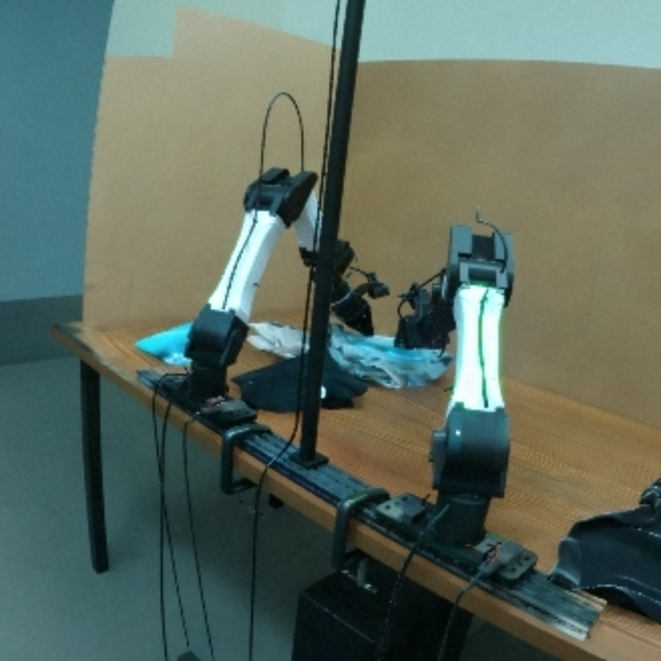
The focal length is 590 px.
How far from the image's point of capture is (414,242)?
1.603 meters

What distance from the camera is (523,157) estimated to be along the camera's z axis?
1.360 meters

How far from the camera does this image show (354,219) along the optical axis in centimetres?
174.6

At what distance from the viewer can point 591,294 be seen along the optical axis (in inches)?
49.92

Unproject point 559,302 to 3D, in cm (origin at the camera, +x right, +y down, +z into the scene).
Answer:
(53.9, -6.7, 132.4)

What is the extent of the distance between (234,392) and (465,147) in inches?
34.49

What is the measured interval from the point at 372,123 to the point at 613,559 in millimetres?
1381

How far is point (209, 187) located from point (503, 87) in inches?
31.88

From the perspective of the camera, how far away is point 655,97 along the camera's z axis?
3.656 ft

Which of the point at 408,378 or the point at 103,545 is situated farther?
the point at 103,545

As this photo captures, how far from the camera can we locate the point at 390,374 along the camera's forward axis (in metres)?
1.246

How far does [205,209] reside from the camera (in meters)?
1.542

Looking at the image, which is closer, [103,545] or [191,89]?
[191,89]

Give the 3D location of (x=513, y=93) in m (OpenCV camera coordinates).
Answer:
(0.455, -0.599, 1.361)

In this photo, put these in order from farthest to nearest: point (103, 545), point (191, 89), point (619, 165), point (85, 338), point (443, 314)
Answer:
1. point (103, 545)
2. point (191, 89)
3. point (85, 338)
4. point (619, 165)
5. point (443, 314)

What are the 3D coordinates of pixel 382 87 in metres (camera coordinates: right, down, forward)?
(0.149, -0.717, 1.644)

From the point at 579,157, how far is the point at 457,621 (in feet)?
3.604

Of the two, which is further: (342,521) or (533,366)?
(533,366)

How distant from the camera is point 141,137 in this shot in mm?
1361

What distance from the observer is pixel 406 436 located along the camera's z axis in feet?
3.324

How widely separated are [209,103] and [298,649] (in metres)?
1.312

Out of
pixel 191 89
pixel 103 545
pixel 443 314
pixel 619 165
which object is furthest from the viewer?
pixel 103 545

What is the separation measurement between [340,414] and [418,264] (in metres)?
0.659
